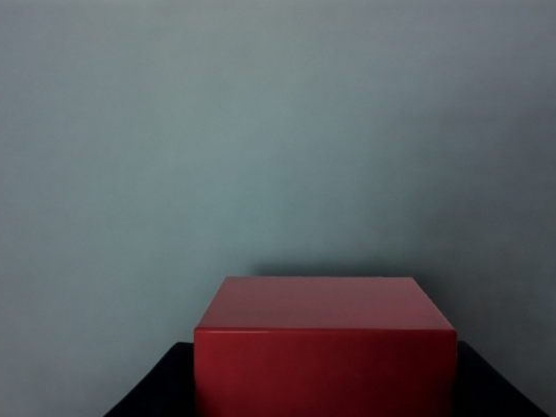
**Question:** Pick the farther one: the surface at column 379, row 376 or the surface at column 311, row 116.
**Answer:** the surface at column 311, row 116

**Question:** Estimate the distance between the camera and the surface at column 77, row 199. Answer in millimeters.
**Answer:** approximately 161mm

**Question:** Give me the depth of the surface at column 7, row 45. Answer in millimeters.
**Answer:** approximately 158mm

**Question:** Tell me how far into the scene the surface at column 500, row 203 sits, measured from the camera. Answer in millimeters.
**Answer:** approximately 155mm

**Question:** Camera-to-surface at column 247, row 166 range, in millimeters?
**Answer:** approximately 158mm

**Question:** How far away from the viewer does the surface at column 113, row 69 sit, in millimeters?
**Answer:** approximately 157mm

